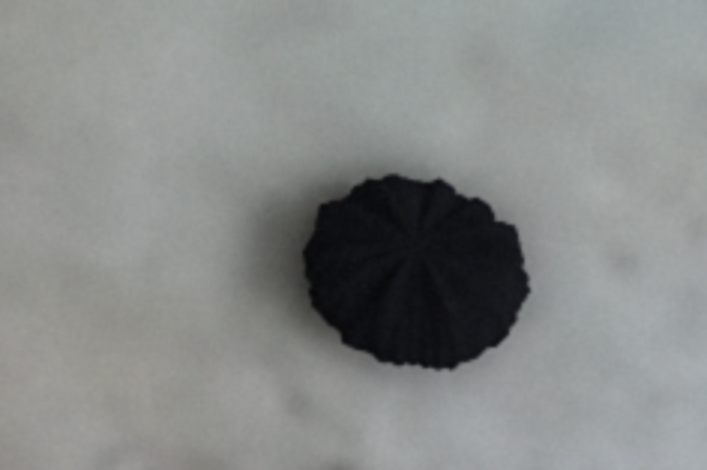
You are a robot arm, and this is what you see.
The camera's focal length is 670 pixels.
**Find the true width of the black cloth located at 408,285. Tell me briefly.**
0.057m, roughly.

